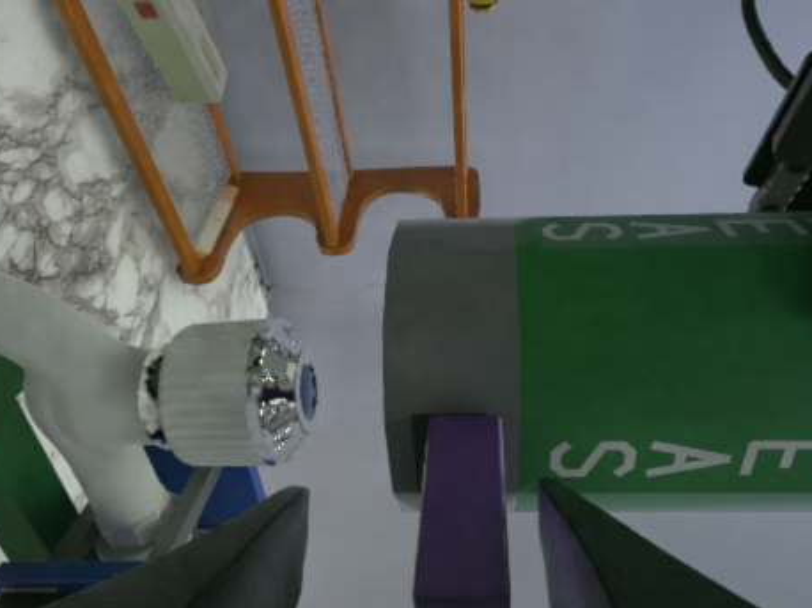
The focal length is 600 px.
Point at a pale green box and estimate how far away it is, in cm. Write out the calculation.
Position in the image: (178, 36)
Edges: (154, 60), (207, 28)
Span in the image = √((207 − 154)² + (60 − 28)²) = 62 px
Real span ≈ 5.5 cm
Depth = focal length × real span / span in the image = 600 × 5.5 / 62 = 53.2 cm
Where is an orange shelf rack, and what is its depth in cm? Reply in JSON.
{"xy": [178, 146], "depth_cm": 57.6}
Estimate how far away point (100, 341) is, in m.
0.150
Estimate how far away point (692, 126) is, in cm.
72.4
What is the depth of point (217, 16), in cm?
66.3
